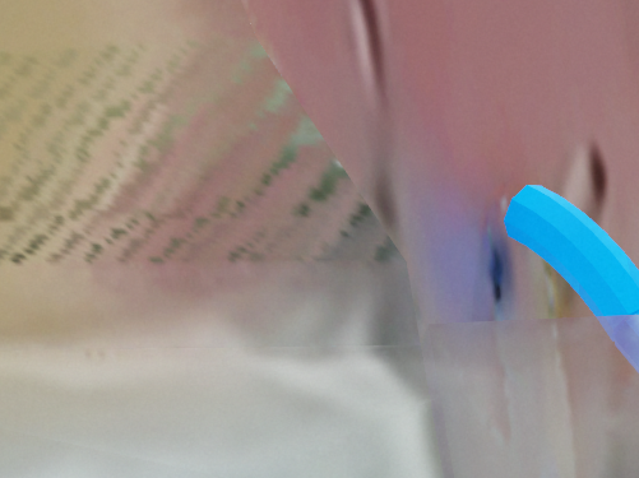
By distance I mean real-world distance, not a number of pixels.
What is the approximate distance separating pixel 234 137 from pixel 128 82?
2.0cm

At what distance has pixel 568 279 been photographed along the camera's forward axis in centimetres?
42.6

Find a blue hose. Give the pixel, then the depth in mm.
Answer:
[586, 245], 422 mm

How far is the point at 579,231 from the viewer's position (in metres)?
0.424

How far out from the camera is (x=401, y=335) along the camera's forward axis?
41.4cm

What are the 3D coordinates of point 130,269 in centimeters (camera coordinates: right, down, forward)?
(-3.6, 0.6, 43.8)

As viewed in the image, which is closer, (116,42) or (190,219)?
(116,42)

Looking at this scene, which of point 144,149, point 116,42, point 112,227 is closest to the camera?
point 116,42

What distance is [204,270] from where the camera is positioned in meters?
0.430

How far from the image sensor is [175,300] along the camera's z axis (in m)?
0.436

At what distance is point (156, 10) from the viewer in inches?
14.57

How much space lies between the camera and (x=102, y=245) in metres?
0.435

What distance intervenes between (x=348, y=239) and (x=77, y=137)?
0.167 feet

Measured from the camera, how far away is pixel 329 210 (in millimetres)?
402

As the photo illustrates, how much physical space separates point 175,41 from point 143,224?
0.060 meters

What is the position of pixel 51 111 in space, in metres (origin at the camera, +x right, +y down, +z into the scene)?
(-0.047, -0.022, 0.401)

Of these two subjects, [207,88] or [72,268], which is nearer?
[207,88]
